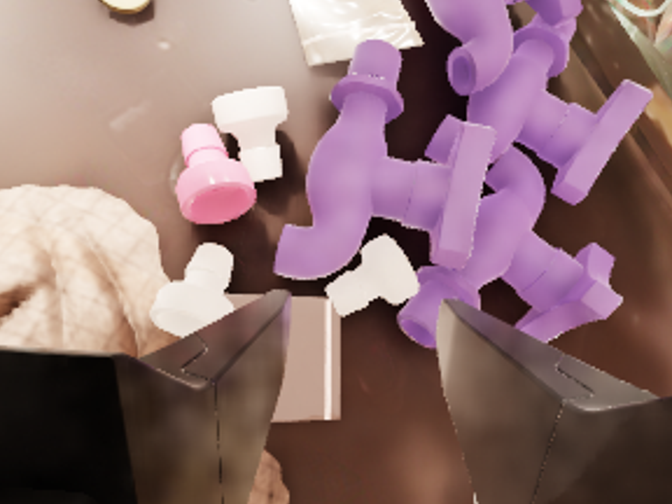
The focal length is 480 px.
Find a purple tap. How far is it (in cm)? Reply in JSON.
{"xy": [339, 211], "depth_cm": 16.0}
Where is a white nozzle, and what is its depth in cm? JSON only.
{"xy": [206, 290], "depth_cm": 14.3}
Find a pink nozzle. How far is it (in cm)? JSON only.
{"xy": [229, 194], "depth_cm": 16.7}
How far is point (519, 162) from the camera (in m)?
0.19
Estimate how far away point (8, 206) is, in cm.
14.6
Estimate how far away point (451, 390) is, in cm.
9.8
